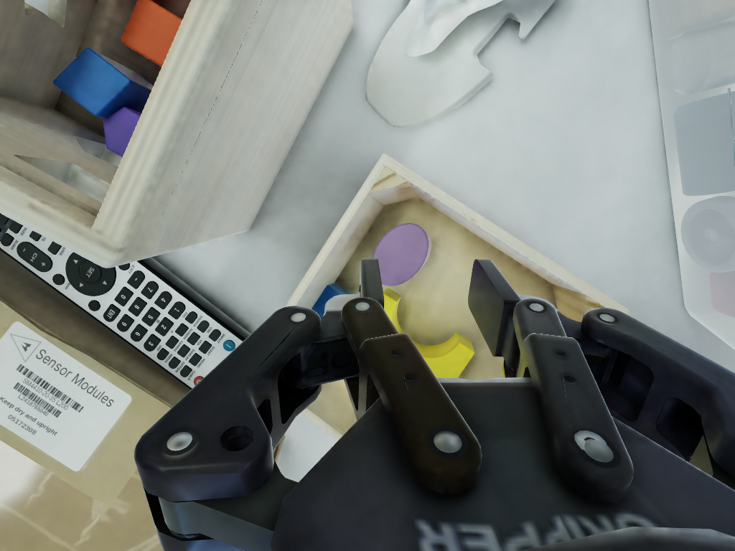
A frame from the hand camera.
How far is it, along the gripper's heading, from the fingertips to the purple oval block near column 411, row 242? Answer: Around 3.5 centimeters to go.
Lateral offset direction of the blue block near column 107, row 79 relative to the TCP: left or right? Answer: left
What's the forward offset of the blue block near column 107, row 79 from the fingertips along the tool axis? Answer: Around 7.4 centimeters forward.
